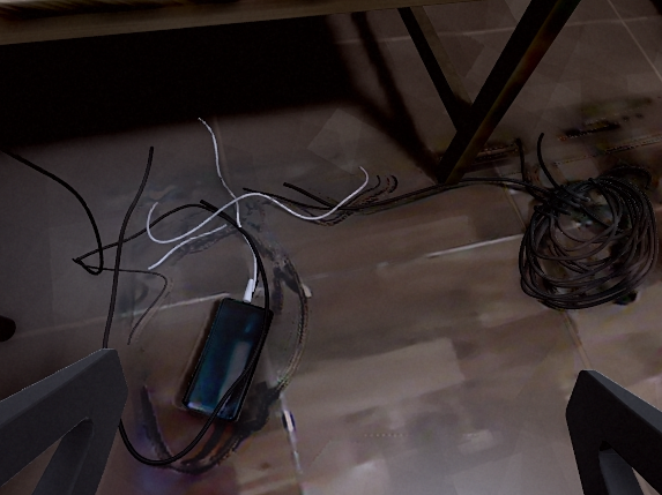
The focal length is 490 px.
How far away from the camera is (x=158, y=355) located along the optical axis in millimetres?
582

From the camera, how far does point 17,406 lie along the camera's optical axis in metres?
0.080

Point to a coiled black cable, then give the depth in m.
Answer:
[564,197], 0.734 m

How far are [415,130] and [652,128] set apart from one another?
0.437 m

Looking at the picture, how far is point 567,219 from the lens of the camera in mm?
753

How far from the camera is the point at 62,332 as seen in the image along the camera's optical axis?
57.9 centimetres

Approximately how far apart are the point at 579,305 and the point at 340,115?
44.9cm

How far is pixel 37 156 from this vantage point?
0.676m

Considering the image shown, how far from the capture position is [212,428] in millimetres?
555

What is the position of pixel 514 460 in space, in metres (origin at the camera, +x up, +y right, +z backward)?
(-0.257, 0.221, -0.584)

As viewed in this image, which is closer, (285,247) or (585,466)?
(585,466)

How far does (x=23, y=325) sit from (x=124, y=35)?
0.481m

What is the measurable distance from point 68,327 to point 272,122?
15.72 inches

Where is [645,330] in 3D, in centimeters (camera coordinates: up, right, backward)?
(-11.7, 44.2, -68.7)

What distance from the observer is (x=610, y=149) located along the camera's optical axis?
32.65 inches

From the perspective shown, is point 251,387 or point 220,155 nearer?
point 251,387

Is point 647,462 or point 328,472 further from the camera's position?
point 328,472

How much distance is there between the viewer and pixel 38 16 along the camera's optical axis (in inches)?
13.46
